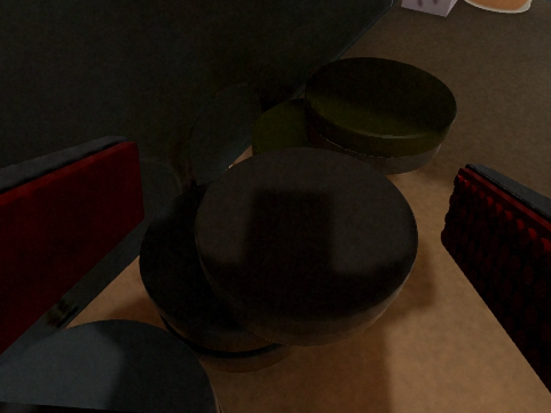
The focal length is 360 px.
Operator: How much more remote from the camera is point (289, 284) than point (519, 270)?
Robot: Roughly 5 centimeters.
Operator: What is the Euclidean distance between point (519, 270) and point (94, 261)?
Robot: Roughly 8 centimeters in a straight line.
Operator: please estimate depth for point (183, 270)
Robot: About 14 centimeters.
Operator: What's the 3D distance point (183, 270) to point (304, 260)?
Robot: Close to 5 centimeters.
